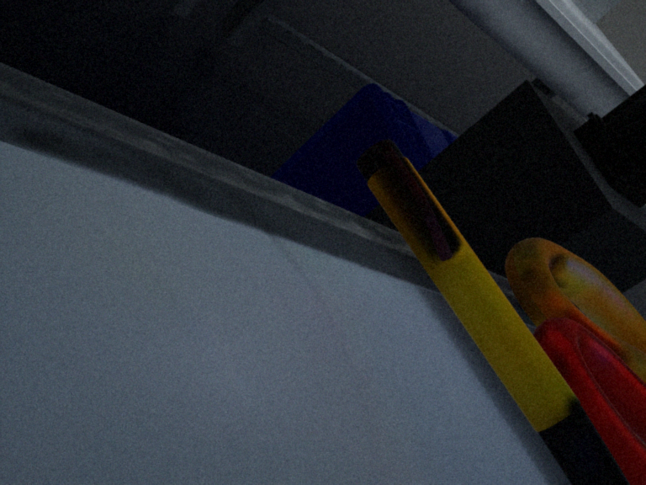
<question>Depth comparison between the spot at (622, 433) and the spot at (541, 99): which is farther?
a) the spot at (541, 99)
b) the spot at (622, 433)</question>
<answer>a)</answer>
<question>dist the spot at (622, 433) to the spot at (548, 353)?
a) 2.9 centimeters
b) 5.5 centimeters
c) 10.3 centimeters</question>
<answer>a)</answer>
<question>From the camera's point of view, is the spot at (366, 103) or the spot at (548, 353) farther away?
a) the spot at (548, 353)
b) the spot at (366, 103)</question>
<answer>b)</answer>
<question>Work out whether the spot at (645, 249) or the spot at (367, 151) is the more distant one.
a) the spot at (367, 151)
b) the spot at (645, 249)</question>
<answer>b)</answer>
<question>Next, the distance between the spot at (366, 103) and the spot at (645, 249).
a) 123.0 centimeters
b) 81.5 centimeters
c) 185.6 centimeters
d) 54.0 centimeters</question>
<answer>d)</answer>
